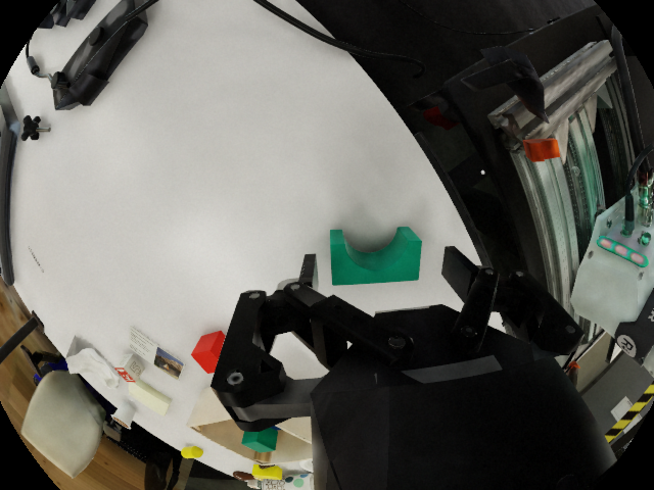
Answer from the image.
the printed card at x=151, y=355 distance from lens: 24.8 cm.
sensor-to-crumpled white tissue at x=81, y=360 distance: 24.4 cm.
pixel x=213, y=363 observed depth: 20.2 cm.
